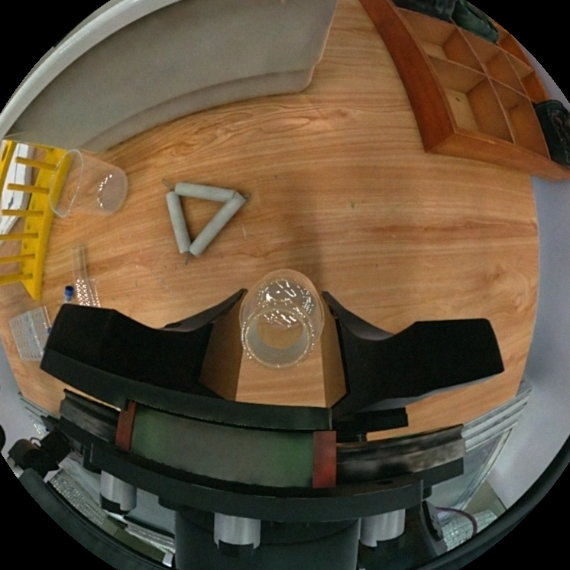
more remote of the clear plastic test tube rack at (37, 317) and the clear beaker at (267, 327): the clear plastic test tube rack
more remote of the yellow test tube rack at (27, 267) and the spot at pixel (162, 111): the yellow test tube rack at (27, 267)
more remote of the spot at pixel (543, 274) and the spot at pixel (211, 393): the spot at pixel (543, 274)
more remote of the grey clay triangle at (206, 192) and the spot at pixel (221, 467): the grey clay triangle at (206, 192)
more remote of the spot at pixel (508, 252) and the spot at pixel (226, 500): the spot at pixel (508, 252)
